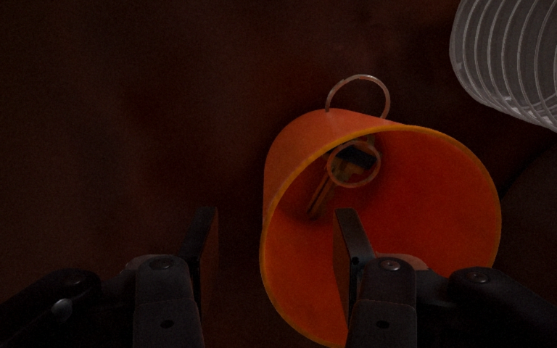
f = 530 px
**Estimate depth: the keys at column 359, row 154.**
22.2 cm

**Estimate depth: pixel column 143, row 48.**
21.7 cm

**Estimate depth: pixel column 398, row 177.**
23.1 cm

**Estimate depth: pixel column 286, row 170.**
16.6 cm

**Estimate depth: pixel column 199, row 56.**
22.1 cm

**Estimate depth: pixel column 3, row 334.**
9.8 cm

